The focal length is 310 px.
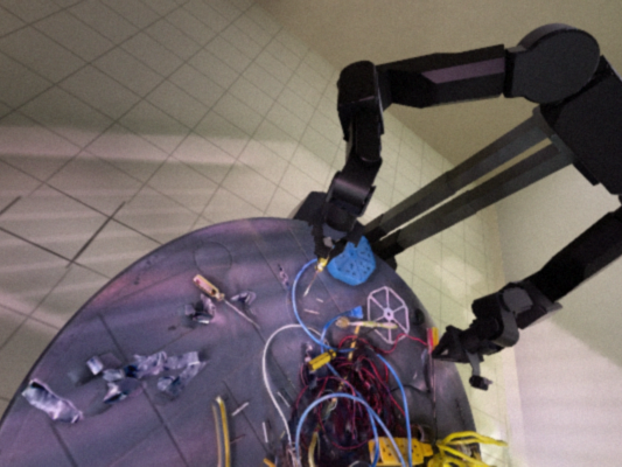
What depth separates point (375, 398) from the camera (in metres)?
0.653

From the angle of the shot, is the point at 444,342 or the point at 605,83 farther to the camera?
the point at 444,342

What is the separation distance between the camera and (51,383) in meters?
0.429

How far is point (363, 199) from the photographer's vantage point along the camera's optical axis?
20.82 inches

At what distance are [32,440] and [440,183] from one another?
3.387 ft

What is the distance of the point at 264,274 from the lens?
0.672 meters

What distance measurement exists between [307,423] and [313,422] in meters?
0.013

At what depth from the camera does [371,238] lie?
1209mm

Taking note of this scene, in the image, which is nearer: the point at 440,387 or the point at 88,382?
the point at 88,382

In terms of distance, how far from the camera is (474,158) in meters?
0.898

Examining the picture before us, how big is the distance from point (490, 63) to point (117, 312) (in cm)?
80.3

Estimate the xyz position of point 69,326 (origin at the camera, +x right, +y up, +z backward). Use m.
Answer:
(-0.362, -0.139, -0.465)

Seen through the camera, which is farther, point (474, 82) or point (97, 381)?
point (474, 82)

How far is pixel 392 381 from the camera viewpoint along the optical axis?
0.732m

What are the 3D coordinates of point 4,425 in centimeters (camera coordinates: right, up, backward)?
(-38.8, -24.2, -39.1)

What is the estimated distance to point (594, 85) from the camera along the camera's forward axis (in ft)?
1.824

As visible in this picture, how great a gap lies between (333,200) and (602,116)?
52.3cm
